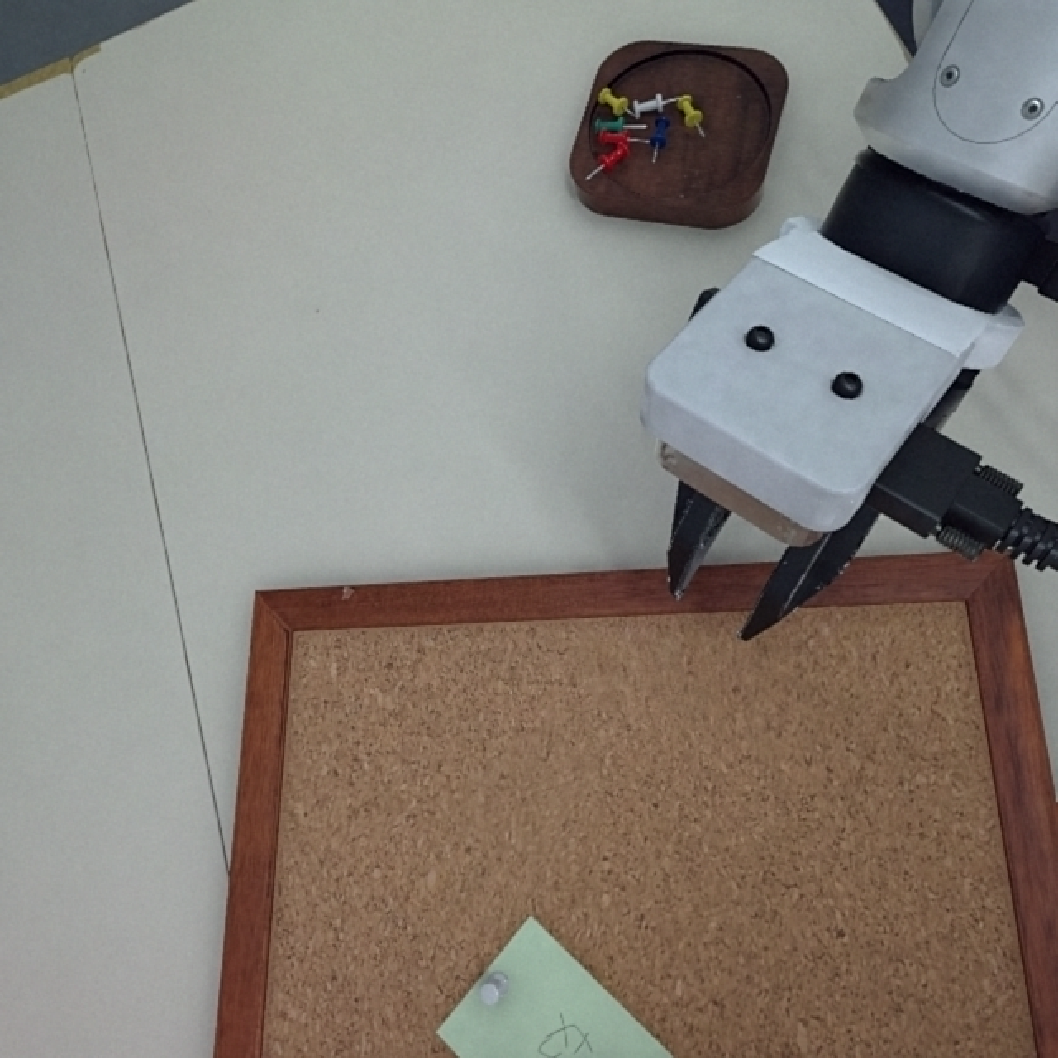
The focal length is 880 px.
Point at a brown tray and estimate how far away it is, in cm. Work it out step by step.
Pixel: (743, 129)
Opposite edges: (582, 119), (776, 145)
Size in the image = √((776 - 582)² + (145 - 119)²) = 196 px
Physical size ≈ 9.1 cm
Depth = focal length × physical size / size in the image = 880 × 9.1 / 196 = 40.9 cm
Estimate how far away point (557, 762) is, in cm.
32.9
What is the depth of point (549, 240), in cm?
41.4
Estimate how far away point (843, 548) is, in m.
0.25
